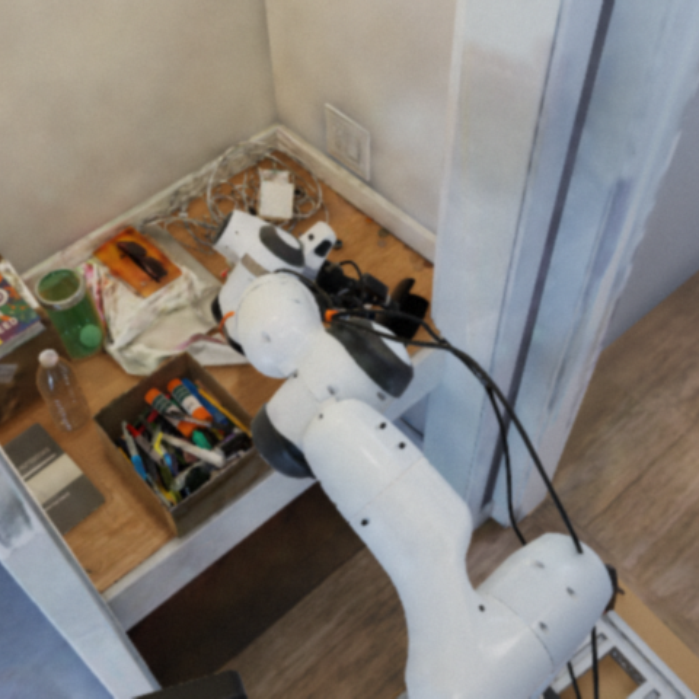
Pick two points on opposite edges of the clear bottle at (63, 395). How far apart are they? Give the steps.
True size ≈ 6.5 cm
Opposite edges: (45, 403), (81, 388)
Apparent size = sqrt((81 - 45)^2 + (403 - 388)^2) = 39 px
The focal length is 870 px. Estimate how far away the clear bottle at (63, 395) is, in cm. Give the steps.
Depth = focal length * true size / apparent size = 870 * 6.5 / 39 = 145.0 cm
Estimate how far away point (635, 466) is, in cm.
221.4
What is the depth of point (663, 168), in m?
1.270
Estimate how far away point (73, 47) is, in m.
1.452
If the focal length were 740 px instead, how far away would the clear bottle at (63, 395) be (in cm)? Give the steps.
Depth = focal length * true size / apparent size = 740 * 6.5 / 39 = 123.3 cm
